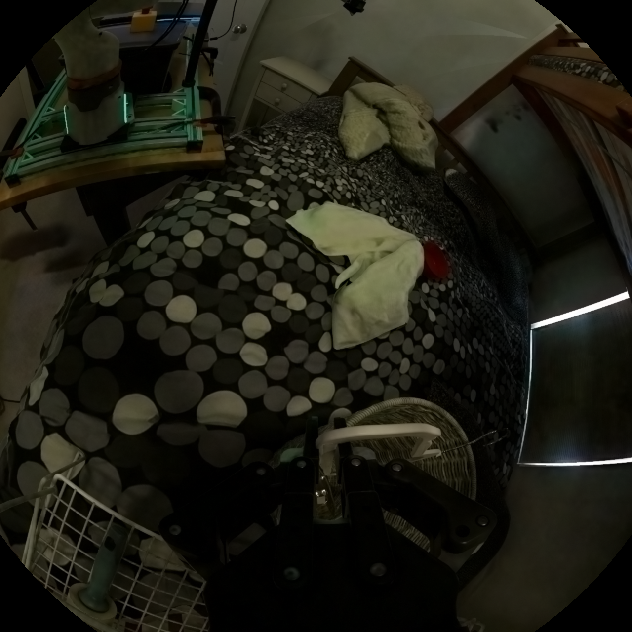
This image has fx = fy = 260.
distance camera to the dark pillow located at x=517, y=310 ... 41 inches
estimated depth of the white clothes hanger located at x=385, y=431 ... 4 inches
depth at the spot at x=367, y=491 ... 4 inches
